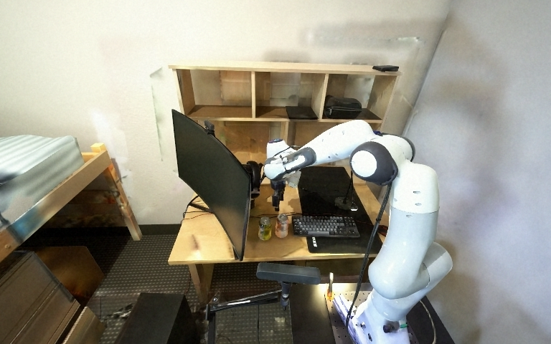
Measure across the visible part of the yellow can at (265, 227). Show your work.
Physical size ~ 12.4 cm
Edges: (265, 216), (265, 240)
Apparent size = 240 - 216 = 24 px
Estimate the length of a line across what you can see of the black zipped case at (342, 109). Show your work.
Physical size ~ 13.3 cm
Edges: (341, 118), (344, 97)
Apparent size = sqrt((344 - 341)**2 + (118 - 97)**2) = 21 px
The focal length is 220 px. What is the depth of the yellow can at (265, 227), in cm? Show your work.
Depth = focal length * physical size / apparent size = 220 * 12.4 / 24 = 113.7 cm
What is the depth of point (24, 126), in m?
1.483
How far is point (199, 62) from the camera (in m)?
1.193
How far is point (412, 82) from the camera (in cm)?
150.0
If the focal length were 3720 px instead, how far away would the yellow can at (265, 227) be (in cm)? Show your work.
Depth = focal length * physical size / apparent size = 3720 * 12.4 / 24 = 1922.0 cm
